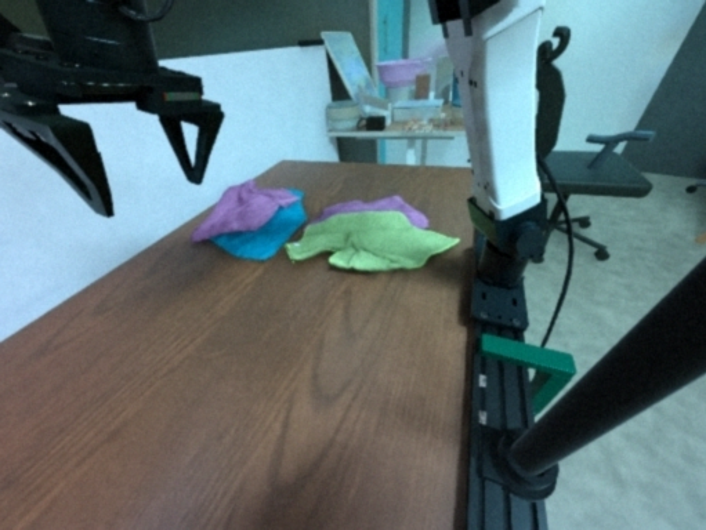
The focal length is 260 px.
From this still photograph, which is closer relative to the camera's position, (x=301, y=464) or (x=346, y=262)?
(x=301, y=464)

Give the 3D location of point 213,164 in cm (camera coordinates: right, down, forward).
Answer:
(-41.5, -29.8, 77.4)

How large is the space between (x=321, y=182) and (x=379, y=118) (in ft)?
2.051

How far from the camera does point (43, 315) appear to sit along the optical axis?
485 mm

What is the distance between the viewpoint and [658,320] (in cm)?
10.3

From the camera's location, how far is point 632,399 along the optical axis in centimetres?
12.1

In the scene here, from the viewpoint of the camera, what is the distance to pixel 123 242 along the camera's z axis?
591 mm

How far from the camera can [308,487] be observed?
0.259m

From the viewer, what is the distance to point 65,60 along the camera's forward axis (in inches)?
6.58

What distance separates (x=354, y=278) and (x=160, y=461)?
351 mm

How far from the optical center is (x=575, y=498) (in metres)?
0.762

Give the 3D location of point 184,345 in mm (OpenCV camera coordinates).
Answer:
(-262, 126, 404)

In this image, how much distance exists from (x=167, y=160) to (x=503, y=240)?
765 mm

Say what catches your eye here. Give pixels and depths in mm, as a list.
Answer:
- blue cloth (259, 247): 580 mm
- green cloth (375, 251): 499 mm
- round container (348, 116): 1281 mm
- purple cloth (243, 202): 709 mm

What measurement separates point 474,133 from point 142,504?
0.498m

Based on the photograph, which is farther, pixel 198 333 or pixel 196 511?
pixel 198 333

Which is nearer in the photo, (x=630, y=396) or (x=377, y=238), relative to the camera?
(x=630, y=396)

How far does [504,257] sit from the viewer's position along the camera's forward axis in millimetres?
358
